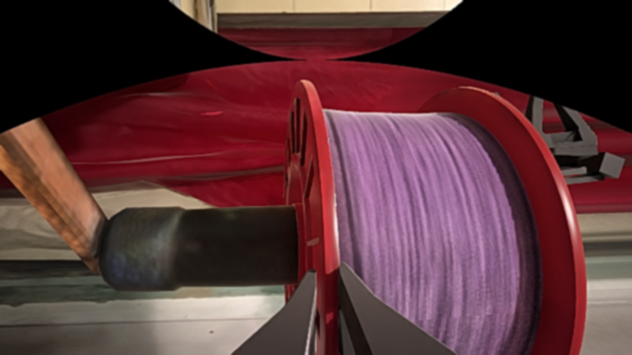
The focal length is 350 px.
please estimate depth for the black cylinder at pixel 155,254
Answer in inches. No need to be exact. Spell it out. Seven inches.
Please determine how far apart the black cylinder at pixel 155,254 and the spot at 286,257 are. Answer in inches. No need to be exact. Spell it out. Three inches.
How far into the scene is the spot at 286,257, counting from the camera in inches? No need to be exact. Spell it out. Seven inches.
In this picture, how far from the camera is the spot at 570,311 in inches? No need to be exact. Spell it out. Five inches.
